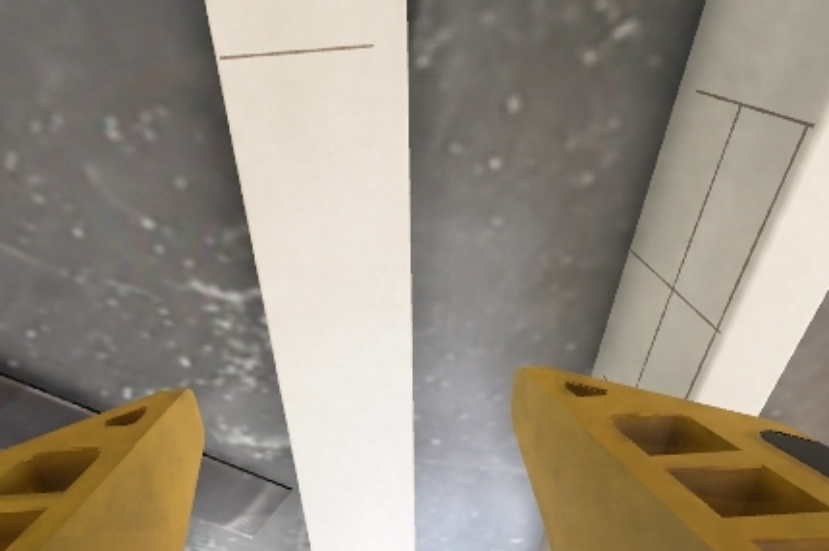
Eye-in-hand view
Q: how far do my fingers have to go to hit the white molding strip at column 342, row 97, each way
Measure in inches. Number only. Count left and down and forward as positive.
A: 0.1, -2.0, 1.5
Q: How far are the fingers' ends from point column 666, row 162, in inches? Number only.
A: 4.0
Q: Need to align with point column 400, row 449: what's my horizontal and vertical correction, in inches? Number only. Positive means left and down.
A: -0.7, 2.5
